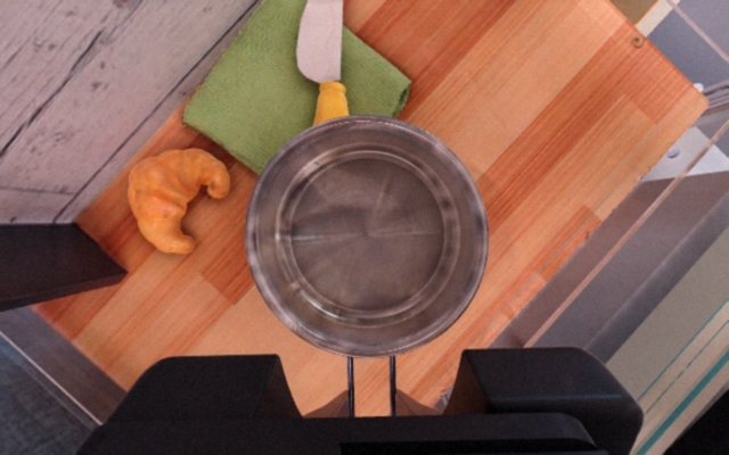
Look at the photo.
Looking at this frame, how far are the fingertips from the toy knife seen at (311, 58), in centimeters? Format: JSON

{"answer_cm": 18.4}

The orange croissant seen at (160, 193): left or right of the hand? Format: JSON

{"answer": "left"}

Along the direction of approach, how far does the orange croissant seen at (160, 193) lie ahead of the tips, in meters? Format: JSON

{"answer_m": 0.068}

